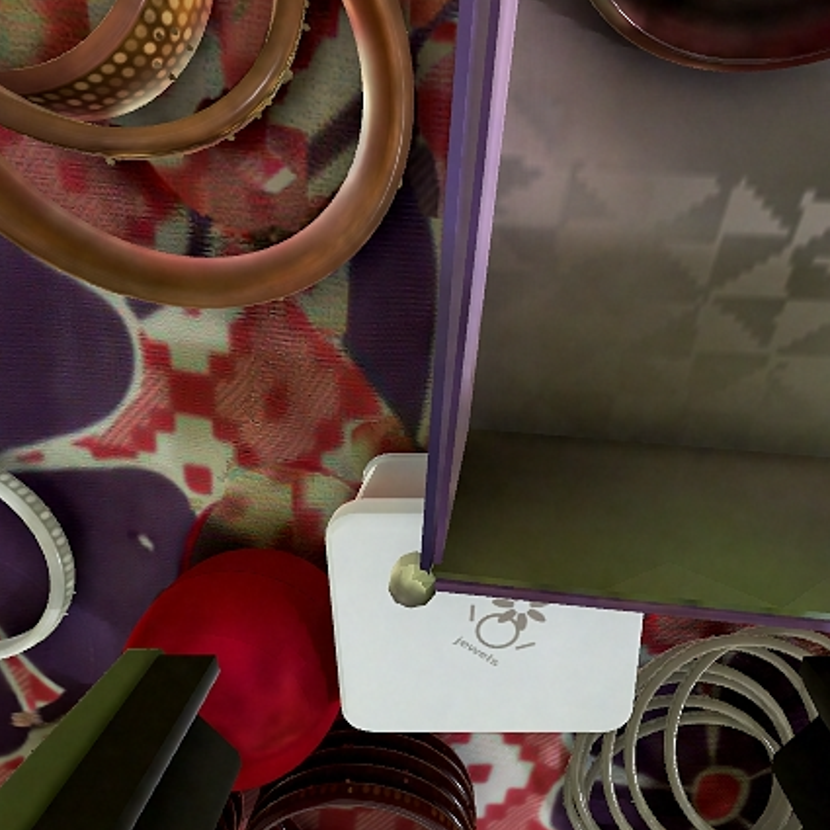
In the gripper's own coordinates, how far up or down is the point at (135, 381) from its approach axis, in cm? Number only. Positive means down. -2.6
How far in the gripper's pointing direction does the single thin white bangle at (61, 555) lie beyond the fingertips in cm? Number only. 4.3
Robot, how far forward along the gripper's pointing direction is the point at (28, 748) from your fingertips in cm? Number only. 4.4
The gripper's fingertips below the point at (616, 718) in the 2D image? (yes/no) no
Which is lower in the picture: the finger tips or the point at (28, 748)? the point at (28, 748)
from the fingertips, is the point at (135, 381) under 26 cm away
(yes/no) yes
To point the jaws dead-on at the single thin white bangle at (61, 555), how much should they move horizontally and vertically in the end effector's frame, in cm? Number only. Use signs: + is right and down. [-11.2, 1.8]
